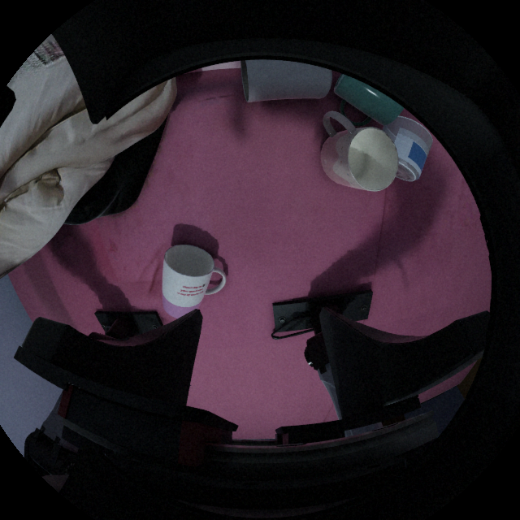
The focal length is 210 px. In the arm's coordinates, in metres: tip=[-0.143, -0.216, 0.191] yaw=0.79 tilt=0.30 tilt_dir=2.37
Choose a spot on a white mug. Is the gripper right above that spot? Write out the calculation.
White mug: at (368, 158)
Where the gripper would land: (261, 223)
Gap right in the picture ≈ 0.175 m
Gap up in the picture ≈ 0.113 m
Picture right, in the arm's axes = (cos(yaw), sin(yaw)) = (cos(0.79), sin(0.79)) = (0.704, 0.710)
Picture up, in the arm's axes = (-sin(yaw), cos(yaw)) = (-0.710, 0.704)
Move = gap right × picture right + gap up × picture up = 0.175 × (0.704, 0.710) + 0.113 × (-0.710, 0.704) = (0.043, 0.204) m
Target = tip + move = (-0.143, -0.216) + (0.043, 0.204) = (-0.100, -0.012) m
Length of the move = √(0.043² + 0.204²) = 0.208 m
Lined up (within 0.02 m)? 0.208 ≥ 0.02, so no
